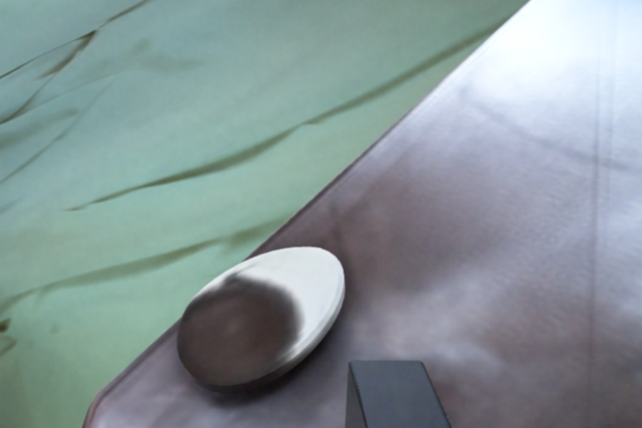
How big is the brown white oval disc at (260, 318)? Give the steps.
Physical span ≈ 3.5 cm
Edge pixels: (185, 369), (340, 265)
Span in pixels = √((340 − 185)² + (369 − 265)²) = 187 px
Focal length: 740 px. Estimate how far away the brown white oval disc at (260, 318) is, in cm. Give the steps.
Distance = focal length × physical span ÷ span in pixels = 740 × 3.5 ÷ 187 = 13.9 cm
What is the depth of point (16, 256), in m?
0.298
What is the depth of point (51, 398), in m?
0.254
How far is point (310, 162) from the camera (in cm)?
30.9
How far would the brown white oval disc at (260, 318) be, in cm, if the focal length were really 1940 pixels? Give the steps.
Distance = focal length × physical span ÷ span in pixels = 1940 × 3.5 ÷ 187 = 36.3 cm
